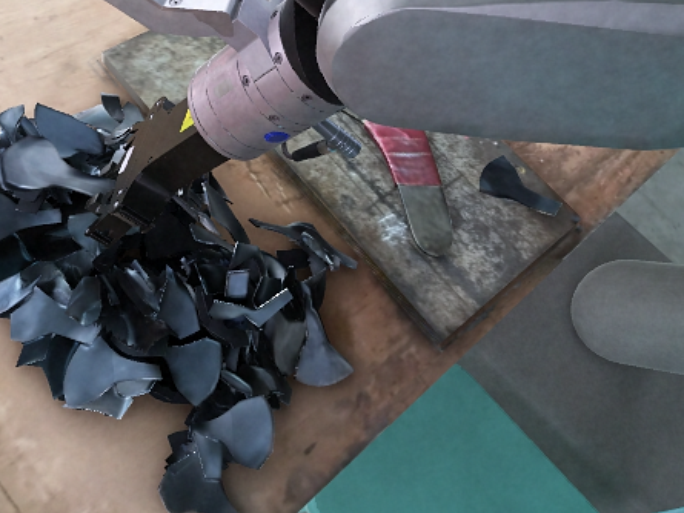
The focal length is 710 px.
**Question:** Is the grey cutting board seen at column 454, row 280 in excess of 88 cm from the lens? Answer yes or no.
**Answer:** No

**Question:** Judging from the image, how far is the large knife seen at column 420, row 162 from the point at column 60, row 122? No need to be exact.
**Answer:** 35 cm or so.

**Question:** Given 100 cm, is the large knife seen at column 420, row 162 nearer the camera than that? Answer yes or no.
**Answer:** Yes

